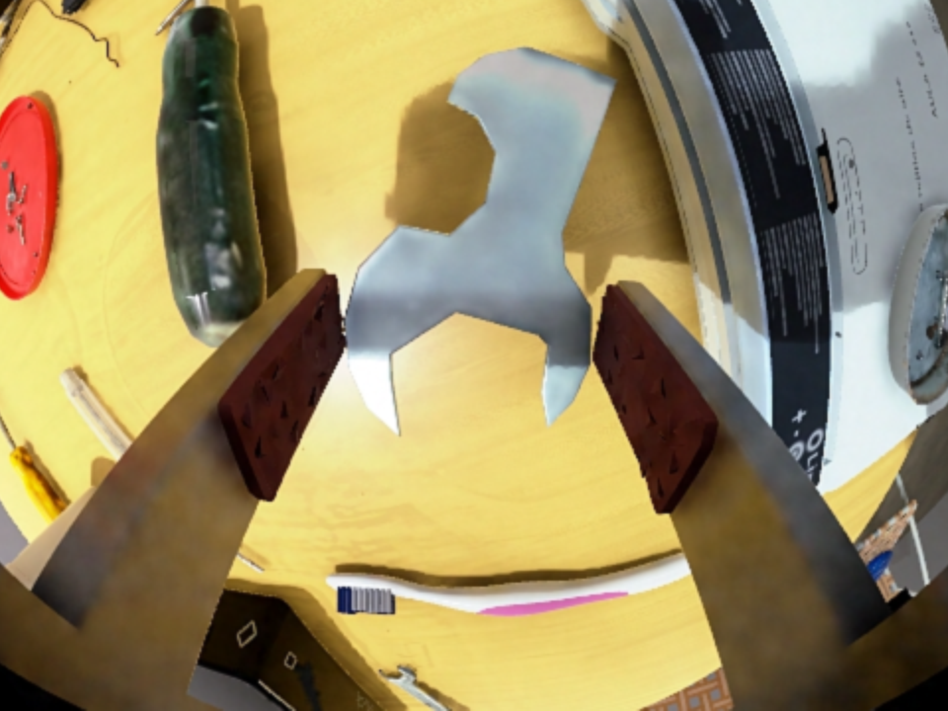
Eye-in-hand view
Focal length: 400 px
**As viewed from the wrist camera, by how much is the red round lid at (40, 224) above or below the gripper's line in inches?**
up: 1.1 inches

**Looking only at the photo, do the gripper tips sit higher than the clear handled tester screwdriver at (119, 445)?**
yes

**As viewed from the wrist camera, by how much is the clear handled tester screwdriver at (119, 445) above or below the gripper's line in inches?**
down: 3.4 inches

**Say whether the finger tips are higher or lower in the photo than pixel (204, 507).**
higher

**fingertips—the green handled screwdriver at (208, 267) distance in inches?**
3.1 inches

